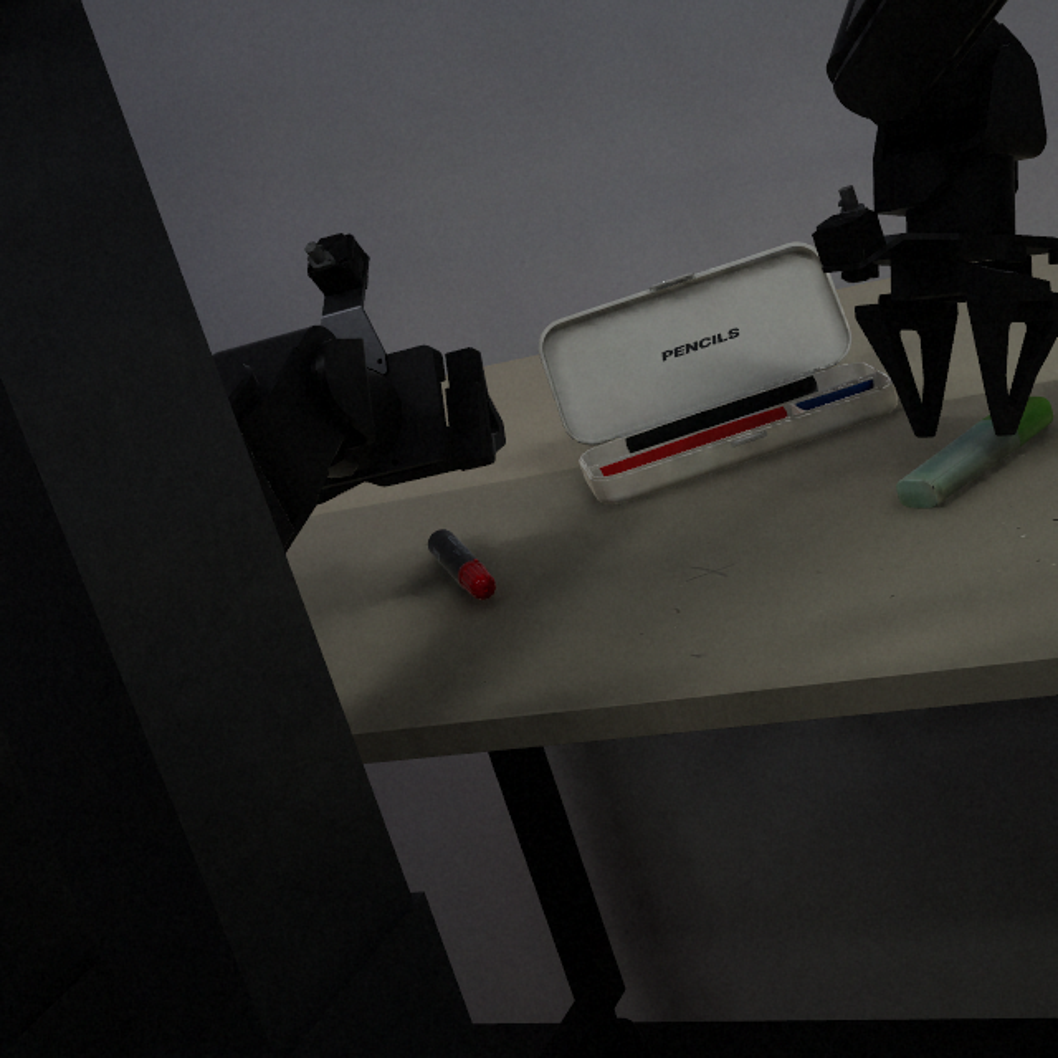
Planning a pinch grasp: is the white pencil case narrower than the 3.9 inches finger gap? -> no
